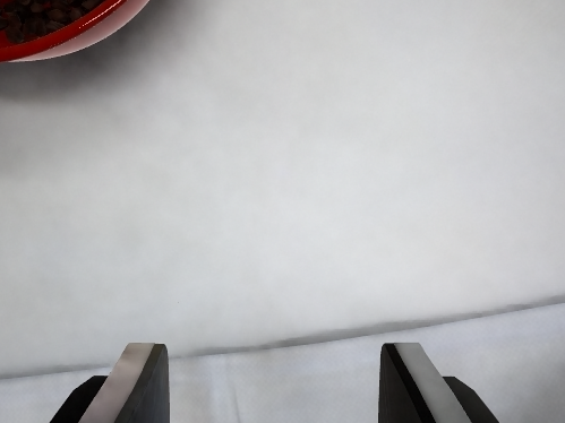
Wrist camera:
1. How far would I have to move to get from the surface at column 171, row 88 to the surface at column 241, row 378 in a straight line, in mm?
129 millimeters
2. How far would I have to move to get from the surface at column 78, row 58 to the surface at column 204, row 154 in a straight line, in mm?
79 millimeters
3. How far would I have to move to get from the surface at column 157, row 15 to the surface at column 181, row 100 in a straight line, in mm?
44 millimeters
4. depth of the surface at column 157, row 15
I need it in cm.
25.8 centimeters
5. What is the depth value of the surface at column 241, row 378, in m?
0.225 meters
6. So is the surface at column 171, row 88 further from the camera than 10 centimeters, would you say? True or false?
True
